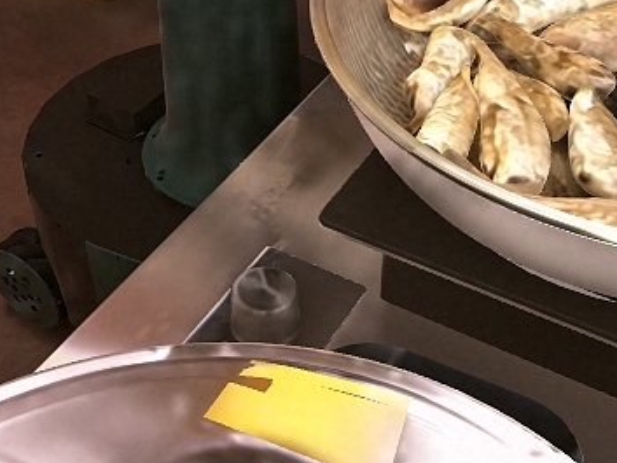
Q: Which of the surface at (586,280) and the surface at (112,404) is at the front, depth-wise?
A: the surface at (112,404)
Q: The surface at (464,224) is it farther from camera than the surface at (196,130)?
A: nope
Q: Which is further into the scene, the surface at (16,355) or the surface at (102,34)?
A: the surface at (102,34)
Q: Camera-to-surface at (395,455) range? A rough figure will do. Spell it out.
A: twenty-seven centimetres
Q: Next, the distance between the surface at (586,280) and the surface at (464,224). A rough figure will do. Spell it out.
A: six centimetres
